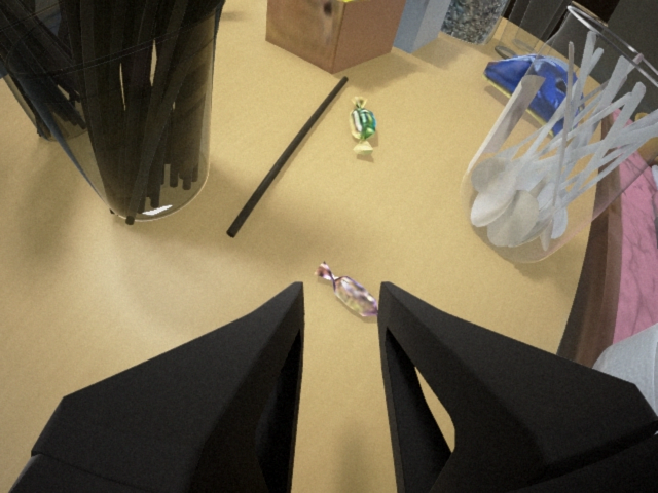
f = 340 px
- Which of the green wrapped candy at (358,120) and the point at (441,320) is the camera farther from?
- the green wrapped candy at (358,120)
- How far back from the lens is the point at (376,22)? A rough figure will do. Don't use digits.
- twenty-nine centimetres
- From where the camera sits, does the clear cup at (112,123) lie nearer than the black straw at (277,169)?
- yes
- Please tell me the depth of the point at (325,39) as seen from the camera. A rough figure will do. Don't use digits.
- twenty-eight centimetres
